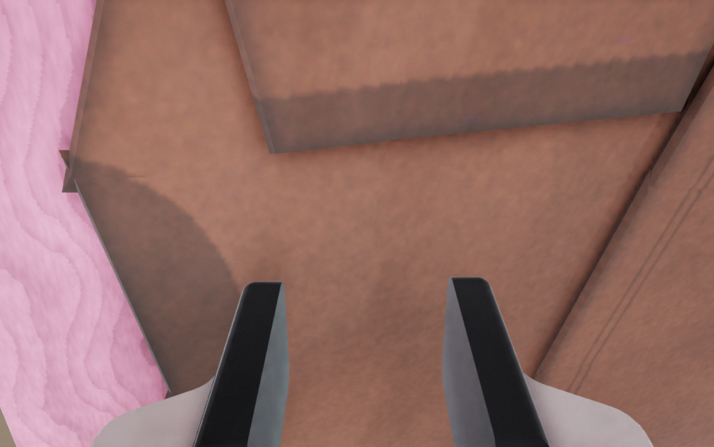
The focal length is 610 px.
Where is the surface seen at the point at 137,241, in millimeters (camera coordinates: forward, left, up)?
(139, 50, -4)

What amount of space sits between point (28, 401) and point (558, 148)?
0.524 feet

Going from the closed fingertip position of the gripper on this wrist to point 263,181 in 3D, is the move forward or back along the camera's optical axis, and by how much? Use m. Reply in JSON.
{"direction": "forward", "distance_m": 0.032}

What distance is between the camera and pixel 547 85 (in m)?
0.133

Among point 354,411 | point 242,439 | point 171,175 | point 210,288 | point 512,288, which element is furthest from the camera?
point 354,411

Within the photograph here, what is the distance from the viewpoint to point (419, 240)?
160 mm

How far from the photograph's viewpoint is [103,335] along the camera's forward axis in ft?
0.530

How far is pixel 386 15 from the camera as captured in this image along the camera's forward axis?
0.115 meters

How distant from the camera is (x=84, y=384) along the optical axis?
0.563 ft

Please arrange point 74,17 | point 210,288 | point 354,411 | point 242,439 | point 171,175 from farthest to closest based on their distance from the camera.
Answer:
point 354,411, point 210,288, point 171,175, point 74,17, point 242,439

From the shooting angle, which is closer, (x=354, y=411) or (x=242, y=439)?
(x=242, y=439)

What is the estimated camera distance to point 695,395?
0.815 ft

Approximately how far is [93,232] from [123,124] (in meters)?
0.033

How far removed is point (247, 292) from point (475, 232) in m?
0.085

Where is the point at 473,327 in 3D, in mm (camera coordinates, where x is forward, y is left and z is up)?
(85, -16, -15)

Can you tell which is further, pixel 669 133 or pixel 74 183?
pixel 669 133

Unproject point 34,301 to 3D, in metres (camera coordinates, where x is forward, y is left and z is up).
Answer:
(0.149, 0.079, -0.019)

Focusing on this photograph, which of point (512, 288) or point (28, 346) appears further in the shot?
point (512, 288)

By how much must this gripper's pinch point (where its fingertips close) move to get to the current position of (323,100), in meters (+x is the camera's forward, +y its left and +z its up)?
(0.018, 0.008, 0.043)

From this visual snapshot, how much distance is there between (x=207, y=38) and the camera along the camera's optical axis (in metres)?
0.113

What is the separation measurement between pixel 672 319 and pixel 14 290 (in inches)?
7.88

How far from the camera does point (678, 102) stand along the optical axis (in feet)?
0.477

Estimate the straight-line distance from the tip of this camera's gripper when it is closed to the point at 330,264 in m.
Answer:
0.055

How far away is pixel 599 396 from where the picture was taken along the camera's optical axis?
0.753 ft

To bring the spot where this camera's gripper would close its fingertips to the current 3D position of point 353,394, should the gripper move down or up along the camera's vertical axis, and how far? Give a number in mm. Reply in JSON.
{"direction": "down", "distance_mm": 38}

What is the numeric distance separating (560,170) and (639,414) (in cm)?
14.3

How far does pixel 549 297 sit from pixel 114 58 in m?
0.141
